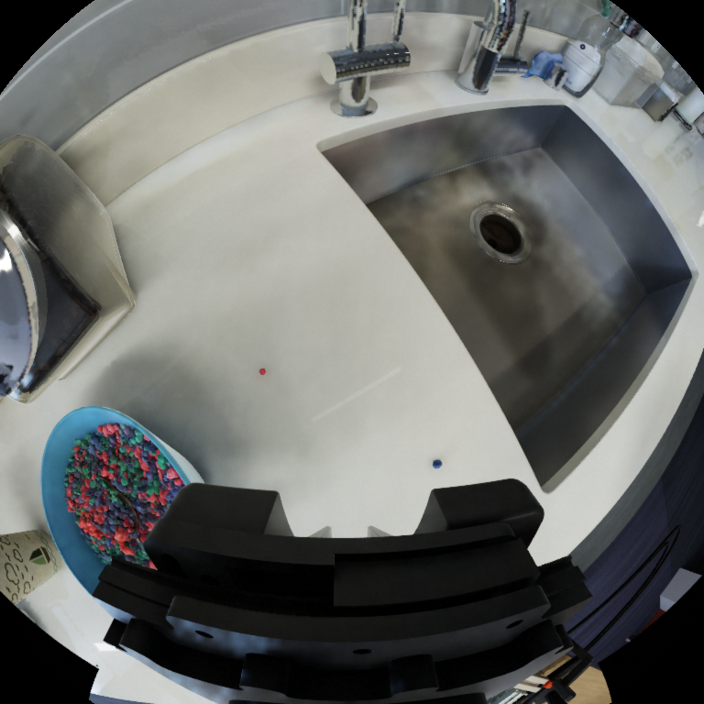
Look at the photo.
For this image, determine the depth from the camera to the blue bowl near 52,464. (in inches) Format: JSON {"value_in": 5.6}
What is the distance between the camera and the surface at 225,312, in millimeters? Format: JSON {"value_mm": 225}
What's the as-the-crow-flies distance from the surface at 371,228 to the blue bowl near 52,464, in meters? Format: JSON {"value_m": 0.337}
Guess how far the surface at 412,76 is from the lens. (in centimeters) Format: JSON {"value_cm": 29.4}
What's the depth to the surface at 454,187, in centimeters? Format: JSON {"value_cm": 43.1}
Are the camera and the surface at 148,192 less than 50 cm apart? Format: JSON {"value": true}
